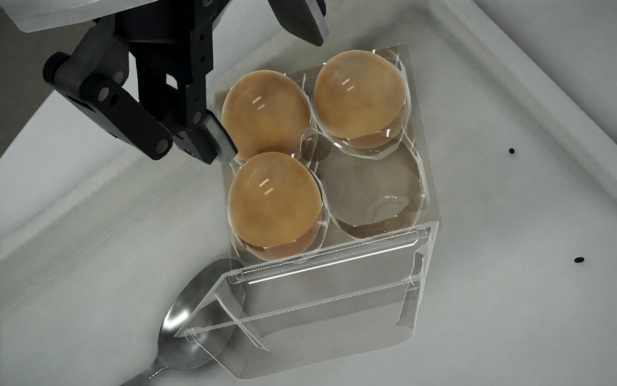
the toy egg at pixel column 370, row 82 depth value (inches): 28.1
depth to pixel column 206, row 148 (inches): 23.4
more distant: pixel column 317, row 26 or pixel column 244, row 66: pixel column 244, row 66
pixel column 258, row 213 depth estimate (inches): 27.7
estimated depth of pixel column 203, row 286 (inches): 29.4
pixel column 401, row 81 to pixel column 244, row 66 dist (inches): 3.7
the toy egg at pixel column 370, row 82 to pixel column 92, row 366 straight line (inches): 7.9
